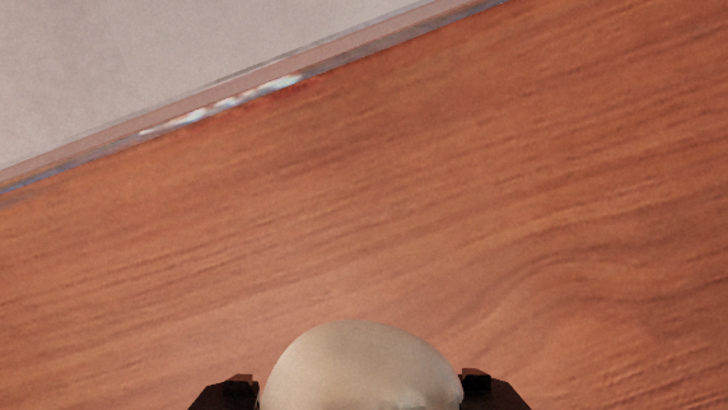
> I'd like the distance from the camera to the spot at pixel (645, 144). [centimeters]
~27.6 cm.
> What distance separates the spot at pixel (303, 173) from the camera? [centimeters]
~27.5 cm.
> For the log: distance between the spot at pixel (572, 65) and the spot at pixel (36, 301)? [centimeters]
~17.8 cm.
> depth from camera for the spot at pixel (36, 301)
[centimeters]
~28.4 cm.
